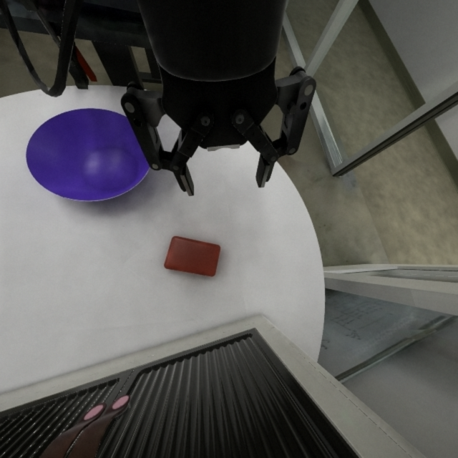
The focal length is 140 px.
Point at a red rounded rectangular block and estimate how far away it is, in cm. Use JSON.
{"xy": [179, 249], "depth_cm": 27.5}
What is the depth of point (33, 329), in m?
0.238
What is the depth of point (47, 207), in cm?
28.1
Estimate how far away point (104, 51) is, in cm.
37.1
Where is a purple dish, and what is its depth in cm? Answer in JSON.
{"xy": [97, 167], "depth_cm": 31.3}
